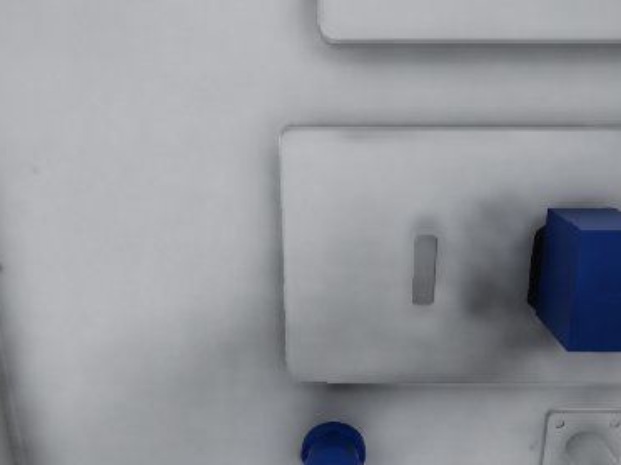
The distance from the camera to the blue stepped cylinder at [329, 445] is 0.120 meters.
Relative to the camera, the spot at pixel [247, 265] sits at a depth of 0.118 meters.
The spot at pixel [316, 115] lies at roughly 0.110 meters from the camera.
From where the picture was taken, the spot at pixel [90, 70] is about 0.110 meters away.
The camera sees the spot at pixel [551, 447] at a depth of 0.124 meters.
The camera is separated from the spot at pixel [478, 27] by 0.096 meters.
